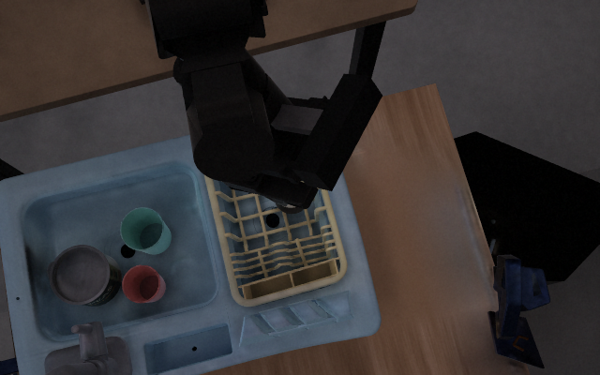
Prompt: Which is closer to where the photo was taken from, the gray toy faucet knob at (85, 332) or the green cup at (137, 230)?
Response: the gray toy faucet knob

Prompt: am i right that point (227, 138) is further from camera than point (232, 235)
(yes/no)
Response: no

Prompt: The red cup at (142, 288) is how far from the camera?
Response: about 76.7 cm

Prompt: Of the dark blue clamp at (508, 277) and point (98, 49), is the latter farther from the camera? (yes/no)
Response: yes

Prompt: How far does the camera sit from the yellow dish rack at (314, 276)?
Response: about 75.1 cm

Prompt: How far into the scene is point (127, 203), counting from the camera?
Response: about 79.3 cm

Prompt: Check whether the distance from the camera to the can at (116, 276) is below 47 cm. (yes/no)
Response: no

